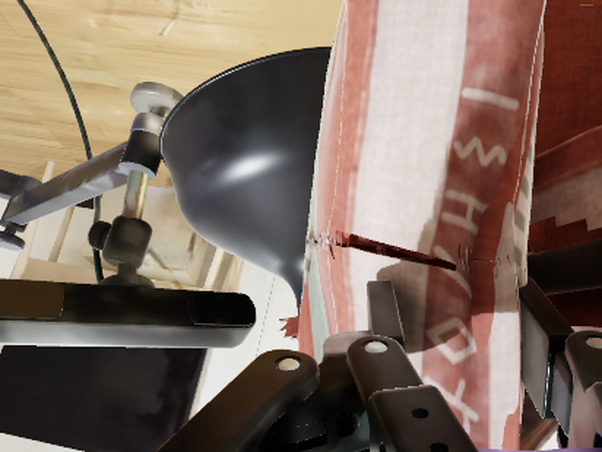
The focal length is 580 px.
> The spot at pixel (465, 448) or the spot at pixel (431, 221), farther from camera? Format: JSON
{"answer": "spot at pixel (431, 221)"}
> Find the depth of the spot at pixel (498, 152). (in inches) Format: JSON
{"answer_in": 6}
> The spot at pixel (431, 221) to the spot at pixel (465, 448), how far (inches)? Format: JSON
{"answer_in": 3}
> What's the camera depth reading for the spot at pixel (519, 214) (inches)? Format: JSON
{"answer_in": 6}
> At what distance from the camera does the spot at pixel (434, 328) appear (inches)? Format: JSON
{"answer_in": 6}
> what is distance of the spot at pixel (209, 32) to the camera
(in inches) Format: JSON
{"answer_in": 79}
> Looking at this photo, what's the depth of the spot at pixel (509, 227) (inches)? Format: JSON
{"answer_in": 6}
